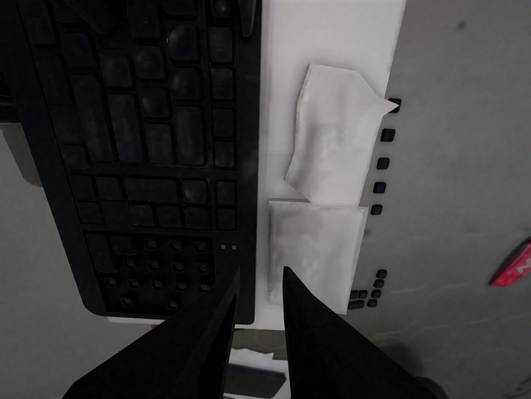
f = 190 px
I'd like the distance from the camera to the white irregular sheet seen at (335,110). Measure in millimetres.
117 millimetres or so.
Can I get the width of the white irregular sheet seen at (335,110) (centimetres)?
5.3 centimetres
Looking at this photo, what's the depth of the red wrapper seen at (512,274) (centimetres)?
It's 41.4 centimetres away.
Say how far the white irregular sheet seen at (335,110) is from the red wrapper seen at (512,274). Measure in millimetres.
About 605 millimetres.
